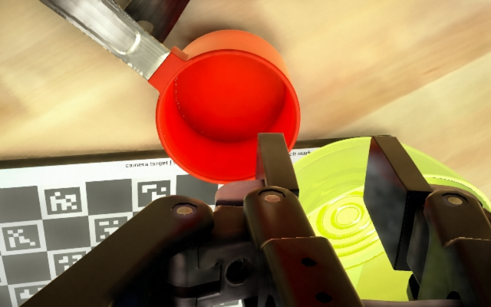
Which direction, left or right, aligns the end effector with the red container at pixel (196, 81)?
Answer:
left
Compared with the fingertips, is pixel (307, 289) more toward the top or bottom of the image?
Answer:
bottom
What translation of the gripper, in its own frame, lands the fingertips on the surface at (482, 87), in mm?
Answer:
right: 99, down: 15, forward: 116
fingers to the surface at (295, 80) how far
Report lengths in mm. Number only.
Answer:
94
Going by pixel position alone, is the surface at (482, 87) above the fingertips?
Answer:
yes
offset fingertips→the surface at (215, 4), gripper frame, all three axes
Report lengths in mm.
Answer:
left: 31, up: 33, forward: 79
